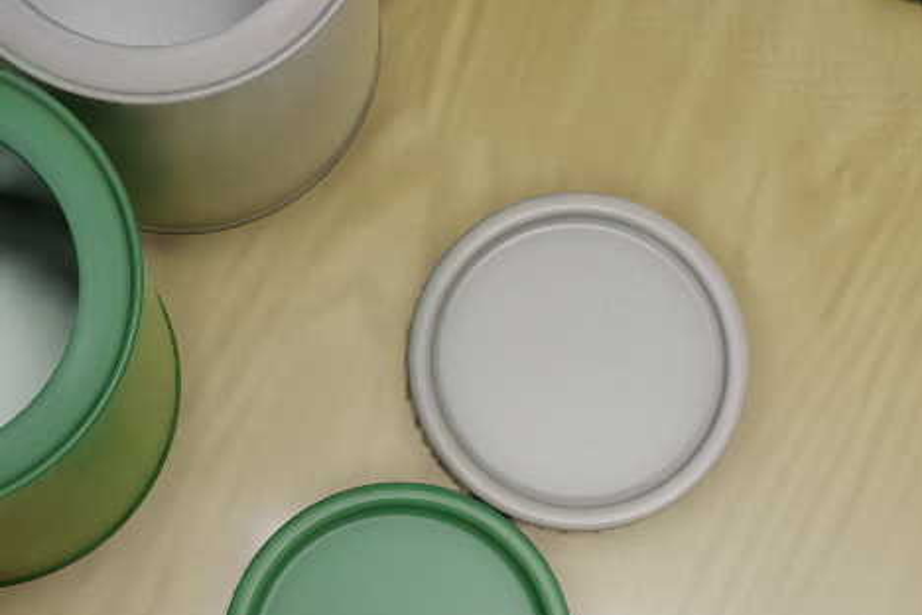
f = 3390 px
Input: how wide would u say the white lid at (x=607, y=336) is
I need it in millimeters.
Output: 87 millimeters
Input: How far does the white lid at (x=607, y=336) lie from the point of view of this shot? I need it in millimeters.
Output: 868 millimeters
